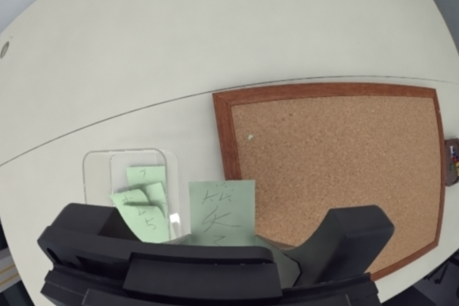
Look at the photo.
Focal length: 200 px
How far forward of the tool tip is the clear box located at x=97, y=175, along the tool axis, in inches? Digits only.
2.8
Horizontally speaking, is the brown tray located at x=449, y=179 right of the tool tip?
yes
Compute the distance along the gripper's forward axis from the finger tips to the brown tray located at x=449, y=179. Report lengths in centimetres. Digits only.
7.1
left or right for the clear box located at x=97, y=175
left
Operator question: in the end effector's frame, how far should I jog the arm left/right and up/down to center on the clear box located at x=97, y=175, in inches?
left: 5.9, then up: 0.4
